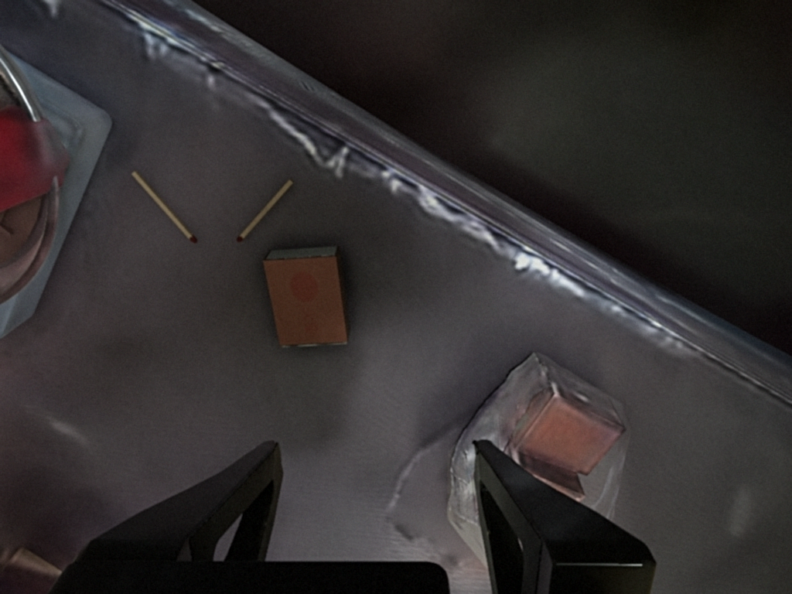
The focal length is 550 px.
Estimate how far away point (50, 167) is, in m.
0.202
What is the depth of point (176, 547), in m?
0.100
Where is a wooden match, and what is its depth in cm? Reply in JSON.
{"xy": [155, 196], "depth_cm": 26.0}
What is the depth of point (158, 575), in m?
0.092
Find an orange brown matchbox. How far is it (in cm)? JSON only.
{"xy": [314, 285], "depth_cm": 26.5}
